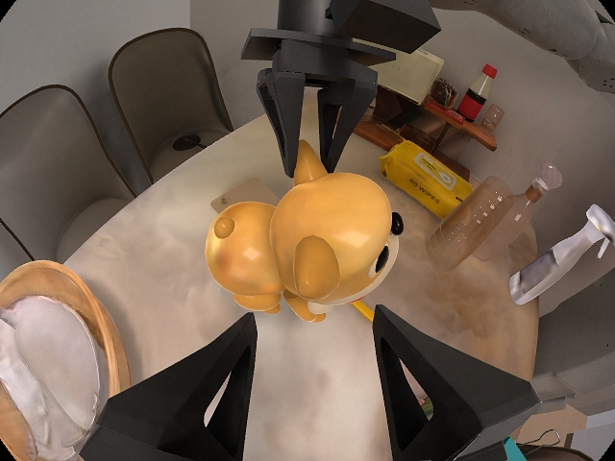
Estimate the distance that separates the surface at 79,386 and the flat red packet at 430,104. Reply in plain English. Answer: Roughly 29.7 in.
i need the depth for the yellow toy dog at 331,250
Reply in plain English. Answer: It's 5.7 in away.
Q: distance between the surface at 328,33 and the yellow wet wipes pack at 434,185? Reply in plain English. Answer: Somewhere around 15.1 in.
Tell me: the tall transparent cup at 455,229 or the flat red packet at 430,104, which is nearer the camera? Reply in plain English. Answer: The tall transparent cup is in front.
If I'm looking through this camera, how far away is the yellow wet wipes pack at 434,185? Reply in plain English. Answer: Close to 17.3 in.
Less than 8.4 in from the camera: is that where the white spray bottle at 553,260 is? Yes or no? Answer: No.
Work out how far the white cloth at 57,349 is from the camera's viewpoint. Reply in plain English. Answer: The white cloth at 57,349 sits about 7.1 in away.
